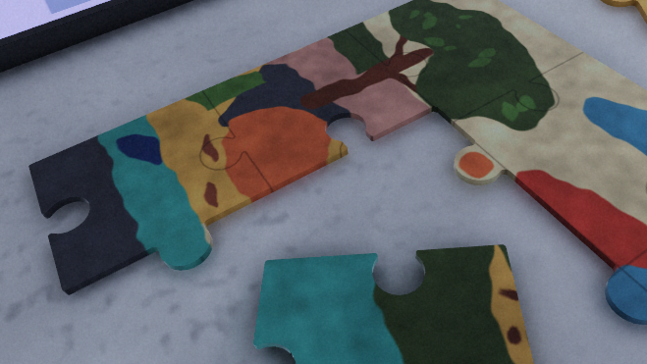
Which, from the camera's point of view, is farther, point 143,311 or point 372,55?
point 372,55

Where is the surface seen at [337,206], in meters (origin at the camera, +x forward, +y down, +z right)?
(0.137, 0.007, 0.004)

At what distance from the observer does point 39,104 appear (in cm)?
18.3

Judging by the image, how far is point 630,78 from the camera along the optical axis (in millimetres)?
155

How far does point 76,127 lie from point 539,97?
0.149m

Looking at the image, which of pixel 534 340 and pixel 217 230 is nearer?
pixel 534 340

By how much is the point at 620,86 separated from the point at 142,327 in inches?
5.94

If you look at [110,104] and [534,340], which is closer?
[534,340]

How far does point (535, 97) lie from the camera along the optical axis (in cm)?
15.0

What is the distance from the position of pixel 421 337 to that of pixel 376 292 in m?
0.014

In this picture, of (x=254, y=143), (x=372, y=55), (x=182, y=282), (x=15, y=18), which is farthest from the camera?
(x=15, y=18)

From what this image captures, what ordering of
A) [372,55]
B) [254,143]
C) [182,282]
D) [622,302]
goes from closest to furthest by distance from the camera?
[622,302]
[182,282]
[254,143]
[372,55]

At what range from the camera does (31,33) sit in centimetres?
19.4

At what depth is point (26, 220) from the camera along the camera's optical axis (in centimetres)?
14.9

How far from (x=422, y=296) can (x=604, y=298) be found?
4.2 centimetres

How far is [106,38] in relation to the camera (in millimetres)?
205

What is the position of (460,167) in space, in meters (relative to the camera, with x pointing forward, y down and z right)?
(0.137, -0.004, 0.038)

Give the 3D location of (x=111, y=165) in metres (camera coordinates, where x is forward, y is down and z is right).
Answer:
(0.155, -0.005, -0.062)

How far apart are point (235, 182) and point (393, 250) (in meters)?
0.049

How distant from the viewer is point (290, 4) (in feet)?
0.676

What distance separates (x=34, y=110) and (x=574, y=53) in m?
0.183

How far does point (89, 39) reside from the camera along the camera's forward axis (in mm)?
206

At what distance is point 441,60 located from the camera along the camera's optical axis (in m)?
0.167
